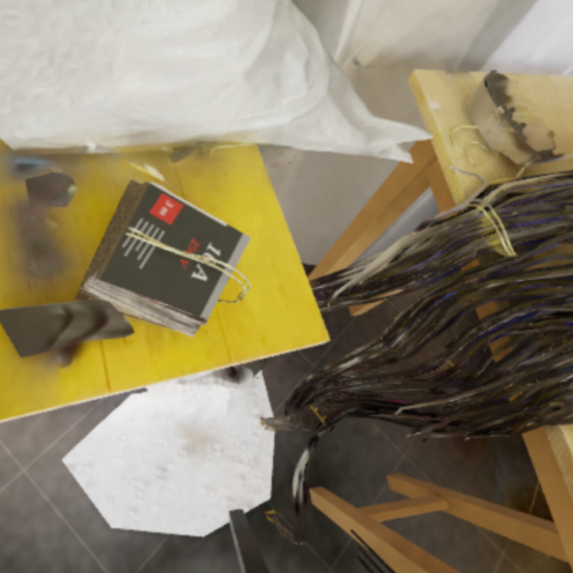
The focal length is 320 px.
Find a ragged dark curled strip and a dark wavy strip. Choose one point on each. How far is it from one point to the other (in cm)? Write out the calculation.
Ragged dark curled strip: pixel (506, 127), depth ≈ 36.6 cm
Dark wavy strip: pixel (41, 325), depth ≈ 31.4 cm
Offset across the image ≈ 54.9 cm
Depth offset = 36.6 - 31.4 = 5.2 cm
Straight-line distance = √(offset across the image² + depth offset²) = √(54.9² + 5.2²) = 55.1 cm
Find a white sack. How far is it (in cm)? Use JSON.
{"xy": [53, 46], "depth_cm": 33.9}
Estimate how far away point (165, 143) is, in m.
0.431
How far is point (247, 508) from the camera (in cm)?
100.3
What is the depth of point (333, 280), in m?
0.470
